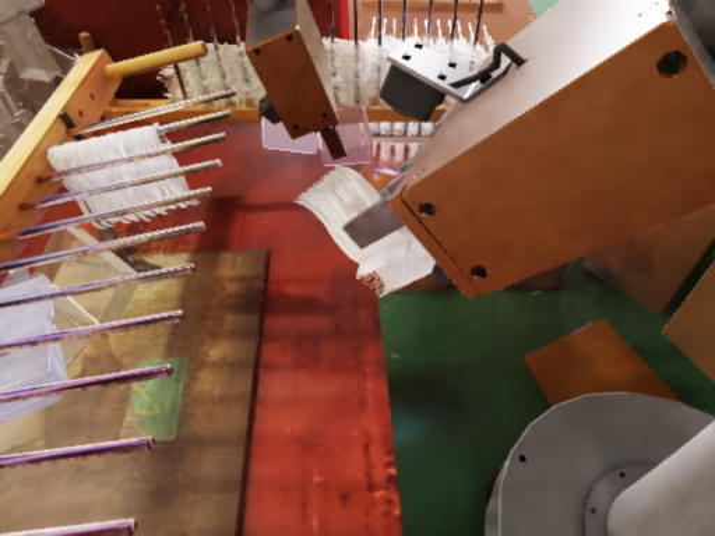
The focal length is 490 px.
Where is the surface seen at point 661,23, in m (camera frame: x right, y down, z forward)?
(0.061, -0.050, 0.098)

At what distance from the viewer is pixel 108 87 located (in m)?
0.425

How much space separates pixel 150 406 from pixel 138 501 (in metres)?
0.068

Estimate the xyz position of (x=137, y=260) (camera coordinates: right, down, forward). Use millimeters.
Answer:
(-212, -7, 470)

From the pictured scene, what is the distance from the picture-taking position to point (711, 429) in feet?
1.856

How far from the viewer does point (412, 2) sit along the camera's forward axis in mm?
1718

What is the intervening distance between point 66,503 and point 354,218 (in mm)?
269

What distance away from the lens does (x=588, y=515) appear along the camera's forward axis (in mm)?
782

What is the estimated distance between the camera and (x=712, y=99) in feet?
0.336

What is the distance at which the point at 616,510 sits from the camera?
756 mm

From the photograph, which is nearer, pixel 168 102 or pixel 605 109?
pixel 605 109

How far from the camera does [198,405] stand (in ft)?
1.195

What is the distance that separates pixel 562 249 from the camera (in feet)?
0.450

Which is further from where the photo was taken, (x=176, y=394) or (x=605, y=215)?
(x=176, y=394)

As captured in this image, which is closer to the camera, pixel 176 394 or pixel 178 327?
pixel 176 394

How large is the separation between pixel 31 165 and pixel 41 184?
0.52 inches

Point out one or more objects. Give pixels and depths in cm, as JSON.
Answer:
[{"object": "flat rectangular board", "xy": [116, 475], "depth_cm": 33.0}]

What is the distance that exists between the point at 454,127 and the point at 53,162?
11.67 inches
